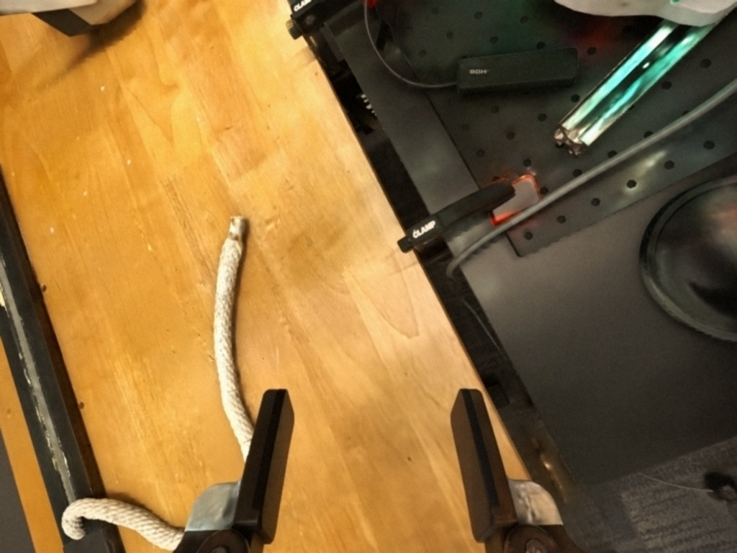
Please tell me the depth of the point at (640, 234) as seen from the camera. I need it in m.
The camera is 0.246m from the point at (640, 234).
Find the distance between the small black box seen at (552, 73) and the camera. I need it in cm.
I'd say 24.3cm.
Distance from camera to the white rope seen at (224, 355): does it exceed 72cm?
no
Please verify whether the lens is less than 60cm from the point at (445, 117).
yes
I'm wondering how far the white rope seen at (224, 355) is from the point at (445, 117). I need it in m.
It's about 0.304m.
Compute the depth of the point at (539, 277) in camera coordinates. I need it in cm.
It's roughly 26.3cm from the lens.
